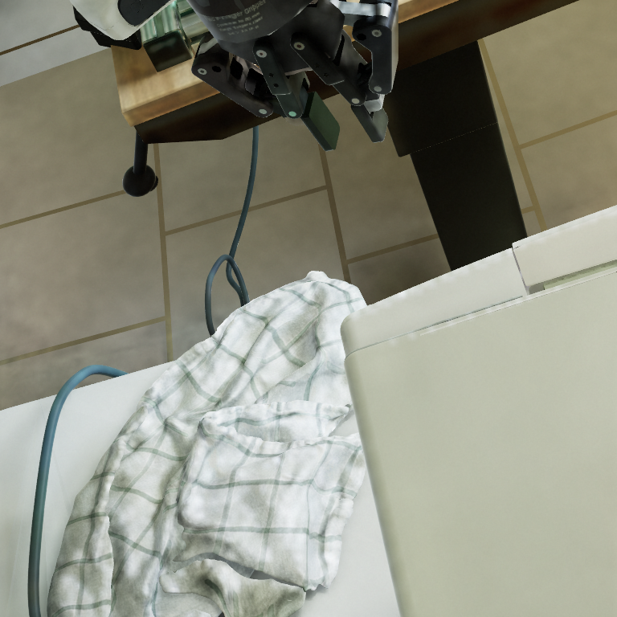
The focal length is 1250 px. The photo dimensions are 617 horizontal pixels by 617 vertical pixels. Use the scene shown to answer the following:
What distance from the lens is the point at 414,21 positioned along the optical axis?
121.8cm

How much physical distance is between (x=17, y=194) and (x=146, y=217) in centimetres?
29.3

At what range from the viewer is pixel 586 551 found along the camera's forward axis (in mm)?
520

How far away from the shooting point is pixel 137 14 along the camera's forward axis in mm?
653

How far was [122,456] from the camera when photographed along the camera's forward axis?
3.257 feet

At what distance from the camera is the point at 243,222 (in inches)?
71.95

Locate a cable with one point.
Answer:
[56, 414]

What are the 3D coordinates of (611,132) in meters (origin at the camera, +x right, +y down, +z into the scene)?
(0.486, -0.283, 2.007)

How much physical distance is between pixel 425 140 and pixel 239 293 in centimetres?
50.3

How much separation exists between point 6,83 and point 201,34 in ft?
4.593

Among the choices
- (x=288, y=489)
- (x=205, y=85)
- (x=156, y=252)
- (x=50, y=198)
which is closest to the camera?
(x=288, y=489)

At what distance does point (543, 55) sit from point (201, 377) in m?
1.324

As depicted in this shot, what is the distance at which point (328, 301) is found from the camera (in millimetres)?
1019

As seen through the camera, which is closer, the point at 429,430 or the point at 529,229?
the point at 429,430

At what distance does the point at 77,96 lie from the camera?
8.007 ft

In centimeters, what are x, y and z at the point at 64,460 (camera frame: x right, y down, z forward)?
(-19.7, 12.3, 101.3)

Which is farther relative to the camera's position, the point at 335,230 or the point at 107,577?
the point at 335,230

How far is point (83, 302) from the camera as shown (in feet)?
6.994
